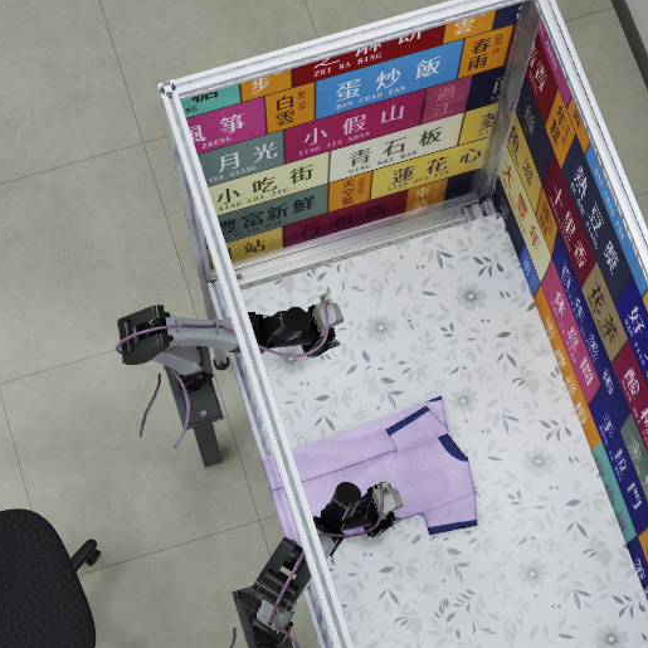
- the point at <240, 585> rearward offset from the point at <217, 185> (centimeters): 89
- the point at <389, 276> to the point at <217, 185> dist (centimeters): 57
- line length the point at <467, 42> to the point at <532, 453> (centimeters): 100
- the point at <360, 68> depth value (centimeters): 299
- range to the point at <532, 453> (centimeters): 352
- sensor-to-point at <389, 276> distance (centimeters): 366
- the point at <467, 42> distance from viewpoint (centimeters): 303
